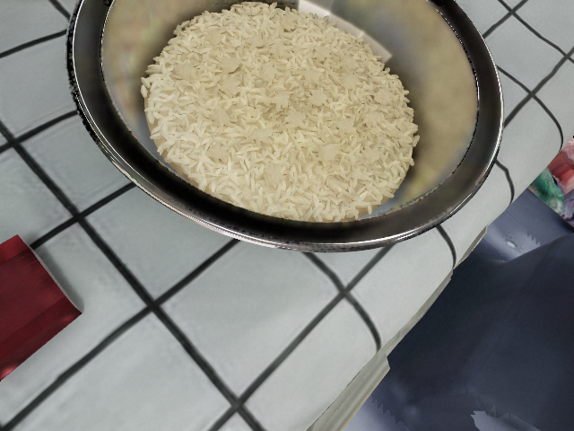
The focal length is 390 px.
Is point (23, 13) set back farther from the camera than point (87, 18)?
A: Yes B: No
A
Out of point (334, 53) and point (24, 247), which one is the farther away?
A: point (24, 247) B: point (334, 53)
B
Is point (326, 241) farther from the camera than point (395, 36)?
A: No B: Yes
A
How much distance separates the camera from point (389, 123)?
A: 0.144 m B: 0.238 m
A
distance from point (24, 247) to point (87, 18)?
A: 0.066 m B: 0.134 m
A
